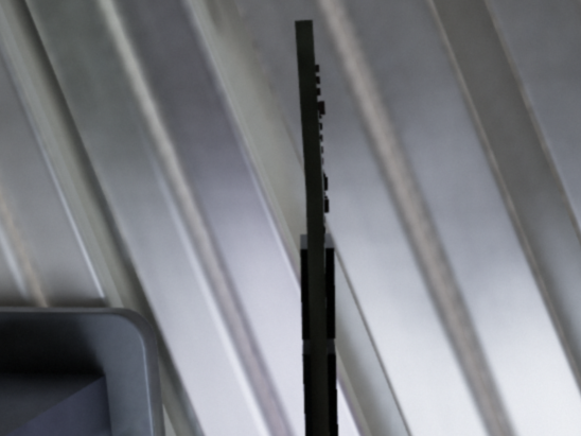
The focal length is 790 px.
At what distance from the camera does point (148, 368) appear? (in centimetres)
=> 15.3
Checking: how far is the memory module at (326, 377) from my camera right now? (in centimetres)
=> 6.7
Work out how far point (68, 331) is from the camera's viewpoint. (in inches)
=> 6.2
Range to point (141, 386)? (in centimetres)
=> 15.3
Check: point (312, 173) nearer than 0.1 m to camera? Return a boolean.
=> true
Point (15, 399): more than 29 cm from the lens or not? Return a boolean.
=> false
